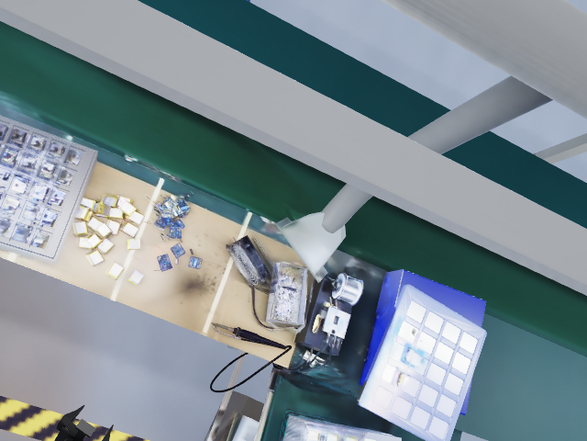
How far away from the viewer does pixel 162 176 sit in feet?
4.944

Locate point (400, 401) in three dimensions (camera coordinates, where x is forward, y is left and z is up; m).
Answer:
(1.501, -0.281, -0.474)

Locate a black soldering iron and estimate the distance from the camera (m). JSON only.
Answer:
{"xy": [251, 338], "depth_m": 1.491}

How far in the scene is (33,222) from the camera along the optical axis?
1279mm

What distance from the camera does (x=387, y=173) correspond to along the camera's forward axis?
2.033ft

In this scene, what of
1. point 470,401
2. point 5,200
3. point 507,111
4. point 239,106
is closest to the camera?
point 239,106

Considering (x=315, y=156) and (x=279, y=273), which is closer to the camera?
(x=315, y=156)

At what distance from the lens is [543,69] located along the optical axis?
789mm

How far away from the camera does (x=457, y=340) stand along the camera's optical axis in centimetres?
159.5

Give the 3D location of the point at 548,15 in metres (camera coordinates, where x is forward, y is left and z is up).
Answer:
(0.754, -0.338, 0.271)

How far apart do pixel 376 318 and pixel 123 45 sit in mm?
1248

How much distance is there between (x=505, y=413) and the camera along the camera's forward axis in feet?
5.732

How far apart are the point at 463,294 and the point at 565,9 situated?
3.342 ft

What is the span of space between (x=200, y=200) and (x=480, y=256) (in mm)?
910

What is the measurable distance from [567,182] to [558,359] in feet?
2.017

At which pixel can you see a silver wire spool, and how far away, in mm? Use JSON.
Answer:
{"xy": [347, 294], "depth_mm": 1474}

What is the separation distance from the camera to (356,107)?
1758mm

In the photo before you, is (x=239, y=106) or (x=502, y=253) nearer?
(x=239, y=106)

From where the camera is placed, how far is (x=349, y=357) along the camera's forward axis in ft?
5.252

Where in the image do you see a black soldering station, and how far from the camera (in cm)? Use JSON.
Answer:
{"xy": [321, 300], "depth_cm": 152.2}

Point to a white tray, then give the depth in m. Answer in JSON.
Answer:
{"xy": [414, 342], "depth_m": 1.544}
